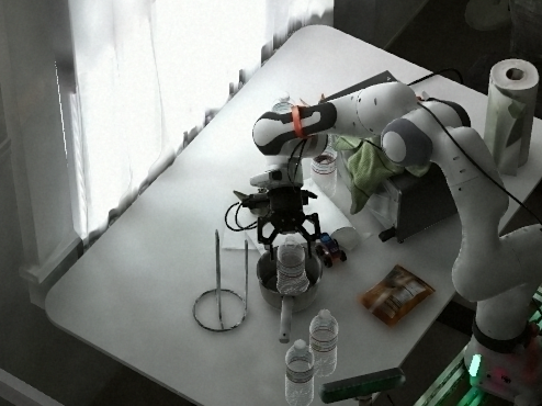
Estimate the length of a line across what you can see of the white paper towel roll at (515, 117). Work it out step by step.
Real span ~ 11.6 cm
Edge pixels: (486, 113), (533, 120)
Span in the image = sqrt((533 - 486)**2 + (120 - 113)**2) = 48 px
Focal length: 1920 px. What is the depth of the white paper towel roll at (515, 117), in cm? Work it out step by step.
Depth = focal length * real span / span in the image = 1920 * 11.6 / 48 = 464.0 cm
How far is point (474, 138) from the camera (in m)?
4.04
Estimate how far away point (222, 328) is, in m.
4.42
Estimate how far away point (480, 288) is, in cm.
398.7
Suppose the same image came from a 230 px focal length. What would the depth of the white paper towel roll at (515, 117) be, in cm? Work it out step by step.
Depth = focal length * real span / span in the image = 230 * 11.6 / 48 = 55.6 cm
